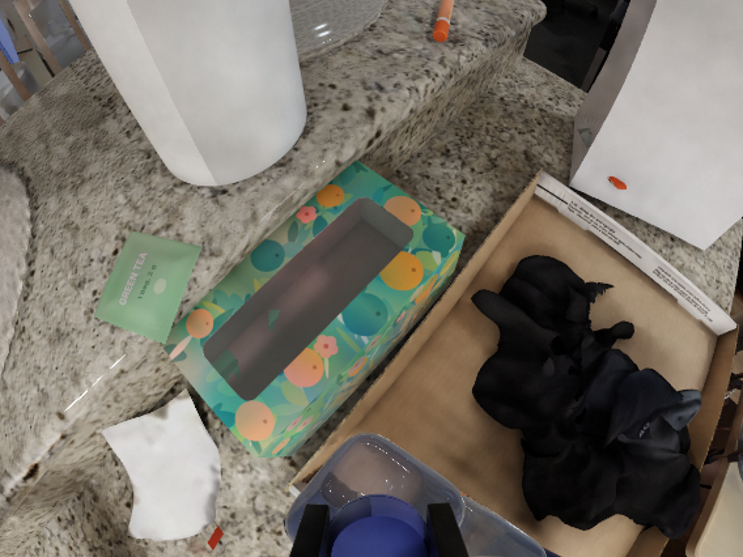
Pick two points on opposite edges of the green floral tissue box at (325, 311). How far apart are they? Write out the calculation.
Actual size ≈ 13.9 cm
Opposite edges: (259, 245), (378, 364)
Apparent size = √((378 - 259)² + (364 - 245)²) = 168 px
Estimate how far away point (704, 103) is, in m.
0.256
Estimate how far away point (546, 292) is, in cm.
34.6
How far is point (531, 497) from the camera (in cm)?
26.3
